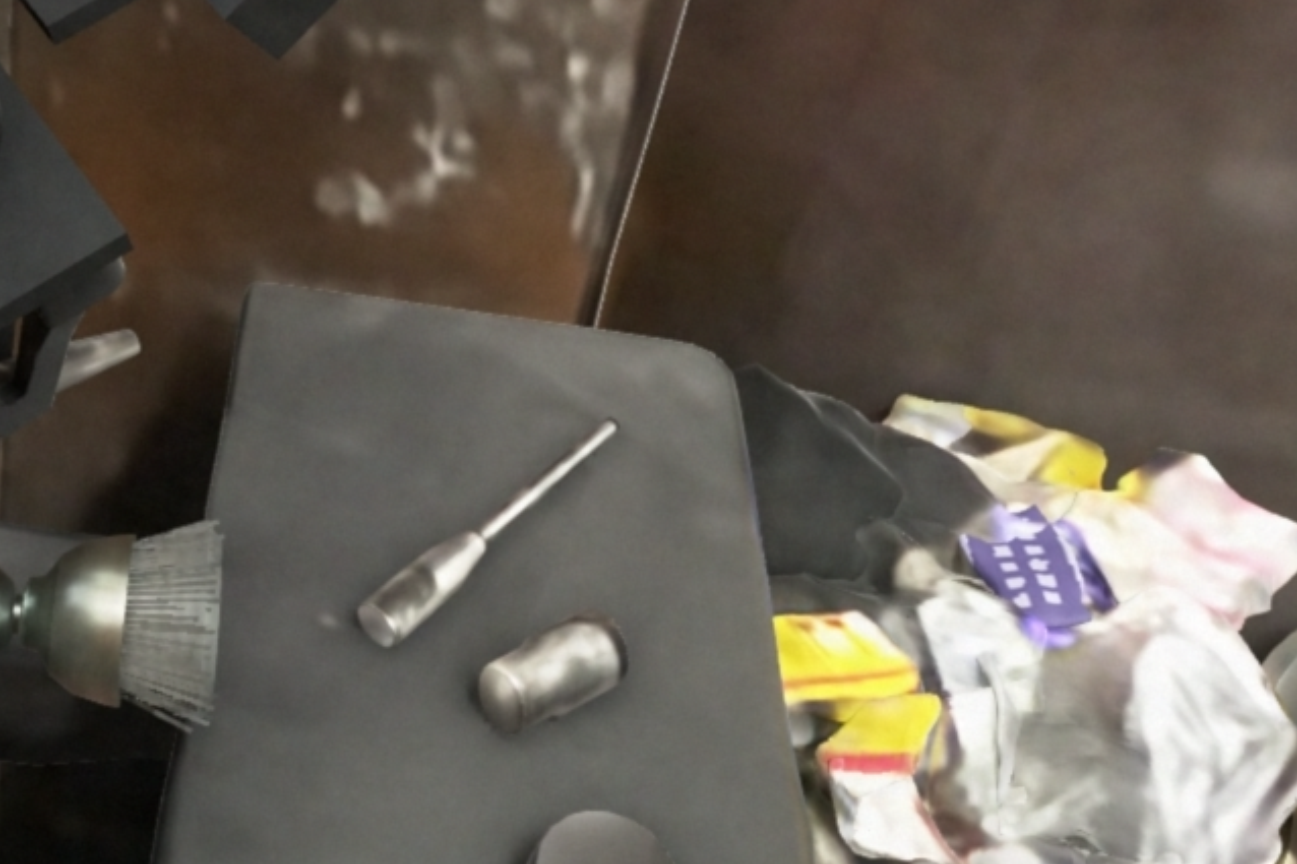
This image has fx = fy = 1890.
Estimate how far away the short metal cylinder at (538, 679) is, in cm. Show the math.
True size: about 4.3 cm
Edge pixels: (483, 710), (621, 634)
Size in the image = sqrt((621 - 483)^2 + (710 - 634)^2) = 158 px
Distance from the camera = focal length * true size / size in the image = 1890 * 4.3 / 158 = 51.4 cm
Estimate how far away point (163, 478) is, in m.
0.771
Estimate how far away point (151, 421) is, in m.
0.751
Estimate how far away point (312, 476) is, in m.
0.582
